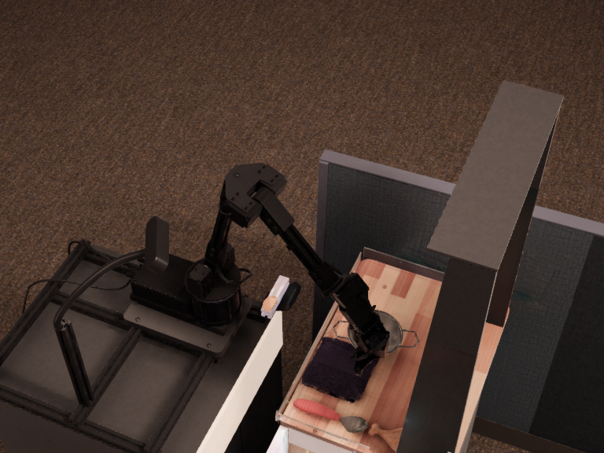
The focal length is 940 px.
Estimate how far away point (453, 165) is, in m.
2.74
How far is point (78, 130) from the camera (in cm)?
287.3
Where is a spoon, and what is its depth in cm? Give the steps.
Position in the image: (303, 404)
Edge pixels: (293, 403), (366, 428)
Size in pixels = √((366 − 293)² + (428 − 403)²) = 77 px
Real size ≈ 12.9 cm
Distance = focal length × real size / size in pixels = 940 × 12.9 / 77 = 157.5 cm
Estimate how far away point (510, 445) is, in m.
2.12
